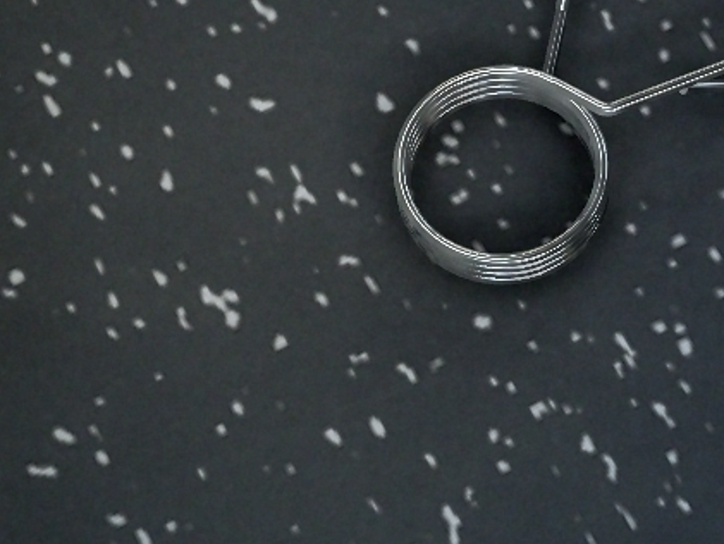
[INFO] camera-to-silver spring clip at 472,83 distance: 26.6 in
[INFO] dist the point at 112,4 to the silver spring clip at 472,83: 4.4 in
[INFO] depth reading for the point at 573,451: 25.6 in
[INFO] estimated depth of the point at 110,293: 26.7 in
